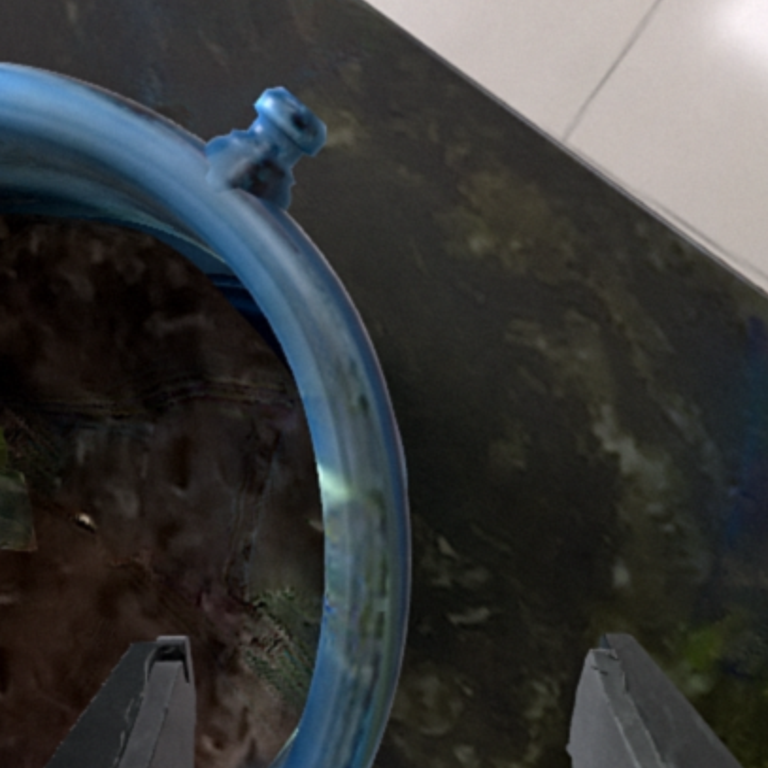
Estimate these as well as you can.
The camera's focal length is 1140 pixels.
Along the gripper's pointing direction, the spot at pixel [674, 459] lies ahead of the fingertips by 12.2 cm.
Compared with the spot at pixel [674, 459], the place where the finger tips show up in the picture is lower.
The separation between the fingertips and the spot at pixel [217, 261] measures 15.7 cm.
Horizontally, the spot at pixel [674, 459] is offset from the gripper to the right.
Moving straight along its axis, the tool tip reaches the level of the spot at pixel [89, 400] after 7.9 cm.
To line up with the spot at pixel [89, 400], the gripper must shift left.
